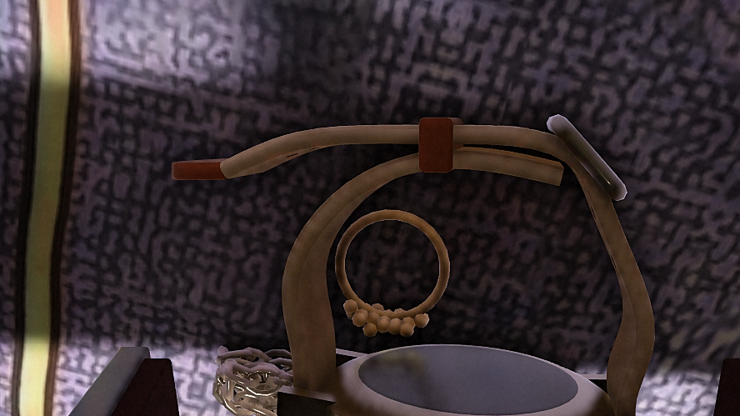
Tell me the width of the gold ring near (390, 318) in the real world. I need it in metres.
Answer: 0.019 metres.
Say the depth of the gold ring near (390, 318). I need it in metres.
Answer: 0.138 metres.
